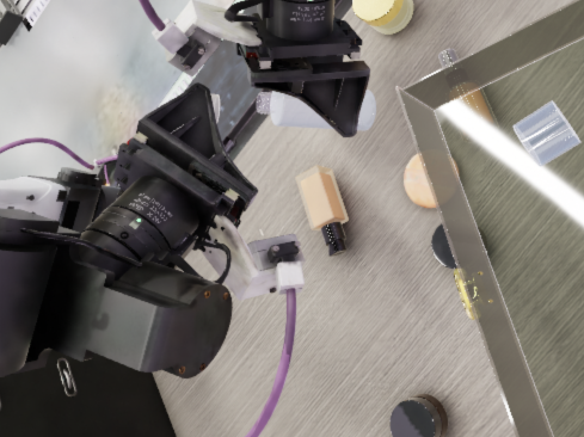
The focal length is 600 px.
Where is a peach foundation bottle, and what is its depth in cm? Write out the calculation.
Pixel: (320, 180)
Edge pixels: (311, 168), (329, 223)
Size in pixels = sqrt((329 - 311)^2 + (223 - 168)^2) = 58 px
Actual size ≈ 6.3 cm
Distance from the camera = focal length * actual size / size in pixels = 600 * 6.3 / 58 = 65.2 cm
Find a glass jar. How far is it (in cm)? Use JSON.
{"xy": [407, 16], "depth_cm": 65.4}
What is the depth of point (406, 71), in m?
0.654
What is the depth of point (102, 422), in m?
0.643
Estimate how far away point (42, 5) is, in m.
1.017
